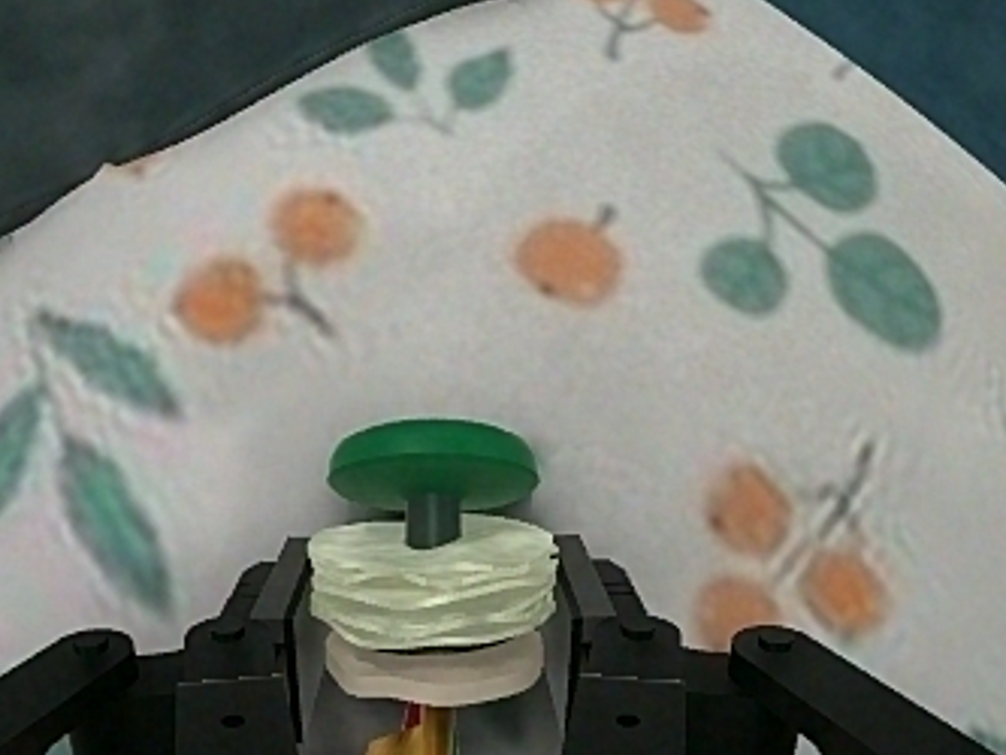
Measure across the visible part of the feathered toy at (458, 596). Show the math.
Real span ≈ 3.9 cm
Opposite edges: (311, 596), (552, 596)
Apparent span = 552 - 311 = 241 px
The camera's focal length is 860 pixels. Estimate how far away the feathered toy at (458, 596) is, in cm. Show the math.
Distance = focal length * real span / apparent span = 860 * 3.9 / 241 = 13.9 cm
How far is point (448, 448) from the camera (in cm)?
13.3
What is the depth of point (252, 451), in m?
0.18
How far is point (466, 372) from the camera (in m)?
0.18
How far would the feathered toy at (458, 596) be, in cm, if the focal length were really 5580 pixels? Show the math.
Distance = focal length * real span / apparent span = 5580 * 3.9 / 241 = 90.3 cm
